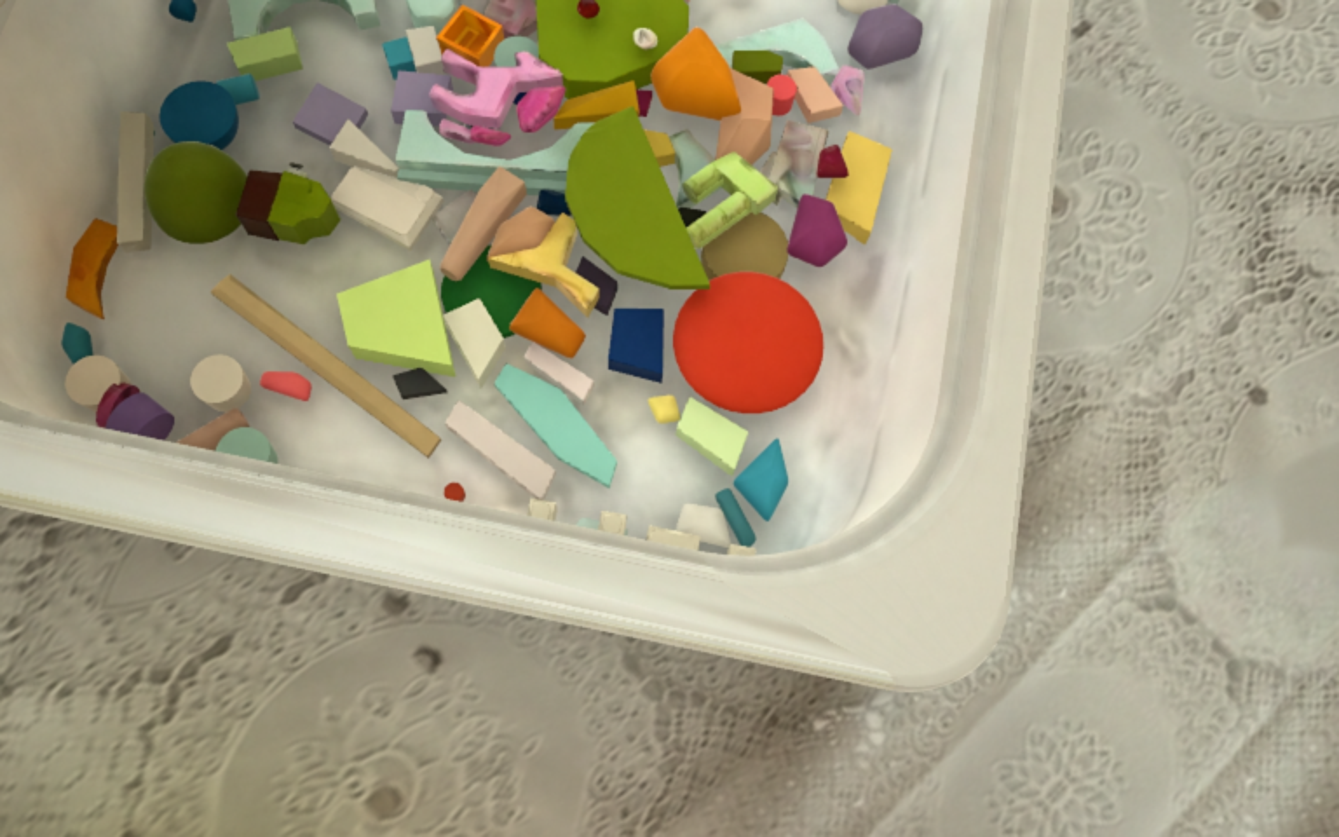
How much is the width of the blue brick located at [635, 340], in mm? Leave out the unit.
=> 17
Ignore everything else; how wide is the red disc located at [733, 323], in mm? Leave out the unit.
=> 47
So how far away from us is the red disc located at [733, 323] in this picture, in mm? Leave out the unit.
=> 354
